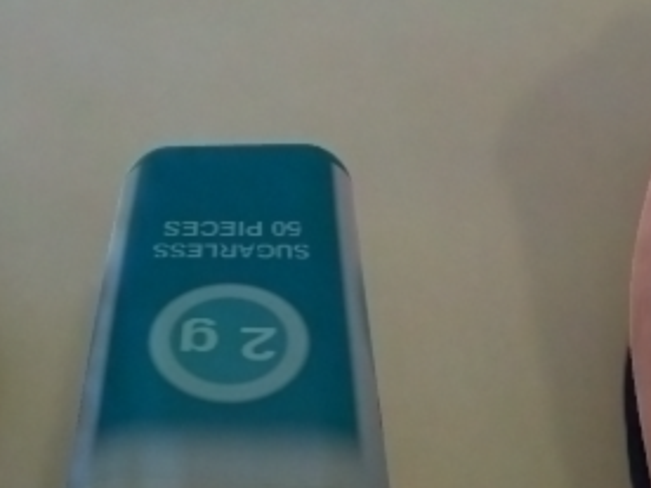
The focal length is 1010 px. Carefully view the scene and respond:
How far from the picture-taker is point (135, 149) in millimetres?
263

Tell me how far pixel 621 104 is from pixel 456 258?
8.5 cm

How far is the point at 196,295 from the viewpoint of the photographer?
0.138 metres

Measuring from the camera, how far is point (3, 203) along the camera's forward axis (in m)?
0.244

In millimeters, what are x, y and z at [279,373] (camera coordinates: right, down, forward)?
(-6, 16, 129)

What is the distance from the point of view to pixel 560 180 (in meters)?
0.261

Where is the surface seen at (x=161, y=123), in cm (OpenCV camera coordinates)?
(-4.5, -3.3, 27.3)

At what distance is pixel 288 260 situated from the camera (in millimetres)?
145

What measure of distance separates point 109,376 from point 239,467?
2.2 cm

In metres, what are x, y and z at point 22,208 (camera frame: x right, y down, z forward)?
(-0.075, -0.009, 0.243)

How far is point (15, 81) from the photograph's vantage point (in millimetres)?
286

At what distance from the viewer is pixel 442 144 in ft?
0.887

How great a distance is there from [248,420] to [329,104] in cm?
17.1

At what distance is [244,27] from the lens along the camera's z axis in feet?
1.033

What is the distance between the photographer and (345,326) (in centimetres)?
13.7
